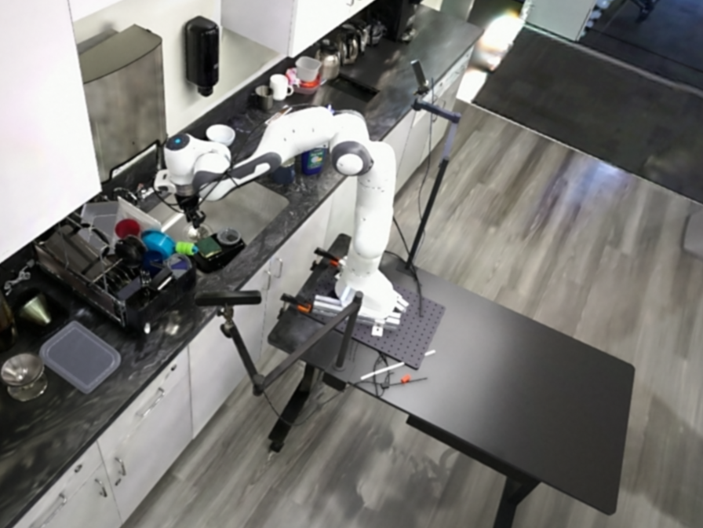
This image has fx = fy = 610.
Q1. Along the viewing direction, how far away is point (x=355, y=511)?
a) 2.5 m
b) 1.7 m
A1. a

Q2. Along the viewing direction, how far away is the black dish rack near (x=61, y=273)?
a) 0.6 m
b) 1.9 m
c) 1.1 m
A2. b

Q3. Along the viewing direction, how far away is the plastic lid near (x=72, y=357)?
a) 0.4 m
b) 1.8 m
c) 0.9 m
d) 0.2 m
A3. b

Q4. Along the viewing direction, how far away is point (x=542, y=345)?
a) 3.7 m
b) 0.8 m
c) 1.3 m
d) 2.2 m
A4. d

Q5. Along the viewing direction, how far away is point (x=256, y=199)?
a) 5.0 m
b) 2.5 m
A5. b

